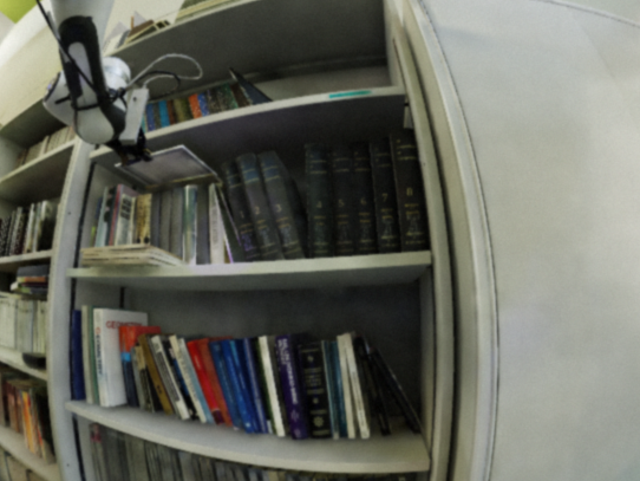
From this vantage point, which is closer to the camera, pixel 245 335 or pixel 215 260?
pixel 215 260

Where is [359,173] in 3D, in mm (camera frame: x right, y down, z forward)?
(89, -150, 704)

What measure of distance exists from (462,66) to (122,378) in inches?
44.90

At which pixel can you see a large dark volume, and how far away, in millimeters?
(292, 223), 693 millimeters

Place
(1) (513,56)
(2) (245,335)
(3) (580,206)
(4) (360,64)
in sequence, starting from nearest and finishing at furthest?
(3) (580,206), (1) (513,56), (2) (245,335), (4) (360,64)

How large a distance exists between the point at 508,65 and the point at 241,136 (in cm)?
66.1

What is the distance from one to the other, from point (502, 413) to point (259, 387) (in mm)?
527

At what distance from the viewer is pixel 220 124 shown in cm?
74.7

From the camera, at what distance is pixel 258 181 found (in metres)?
0.729

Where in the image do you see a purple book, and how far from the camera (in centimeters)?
[292, 362], 66.0 centimeters

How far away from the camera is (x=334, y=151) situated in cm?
72.6

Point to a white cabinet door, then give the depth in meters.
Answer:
(559, 402), 0.344 meters

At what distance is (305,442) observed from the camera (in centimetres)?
60.4

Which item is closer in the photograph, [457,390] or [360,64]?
[457,390]

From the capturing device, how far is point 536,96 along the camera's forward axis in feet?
1.528

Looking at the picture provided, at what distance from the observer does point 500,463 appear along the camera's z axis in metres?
0.339

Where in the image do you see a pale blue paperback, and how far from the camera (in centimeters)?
(189, 362), 73.3 centimeters

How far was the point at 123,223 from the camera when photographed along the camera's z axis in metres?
0.845

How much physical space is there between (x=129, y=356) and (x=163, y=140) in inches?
24.52

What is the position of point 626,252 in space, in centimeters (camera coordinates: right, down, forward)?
(52.0, 1.2, 37.0)

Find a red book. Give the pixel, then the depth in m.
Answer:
[217,414], 0.692 m

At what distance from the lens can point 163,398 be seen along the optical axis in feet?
2.335
